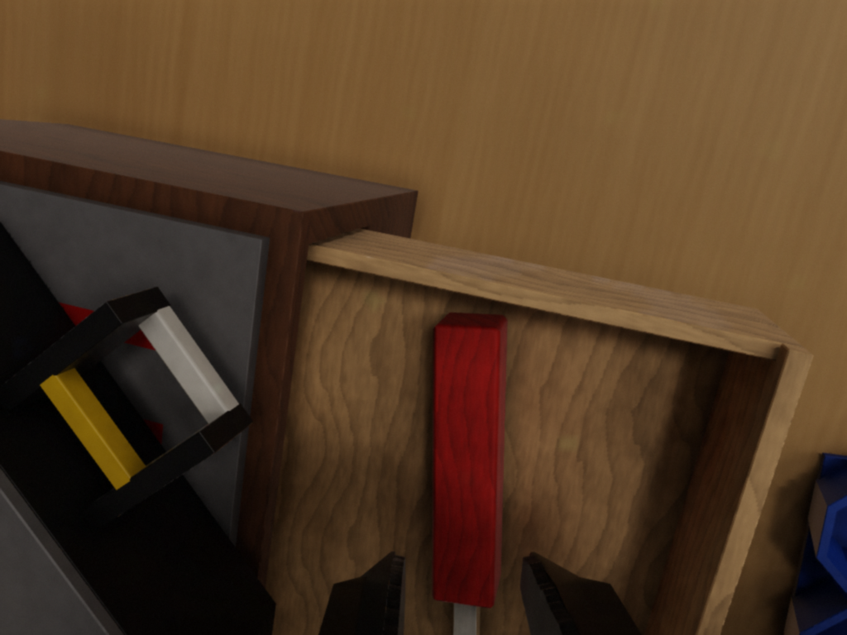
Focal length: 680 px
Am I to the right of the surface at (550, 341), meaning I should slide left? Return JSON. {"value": false}
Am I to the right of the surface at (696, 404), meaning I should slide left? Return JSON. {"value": false}
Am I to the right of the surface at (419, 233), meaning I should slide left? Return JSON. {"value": true}
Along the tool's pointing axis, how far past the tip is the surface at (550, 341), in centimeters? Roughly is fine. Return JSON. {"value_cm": 2}
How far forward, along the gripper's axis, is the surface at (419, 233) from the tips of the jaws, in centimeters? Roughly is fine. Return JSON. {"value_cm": 9}
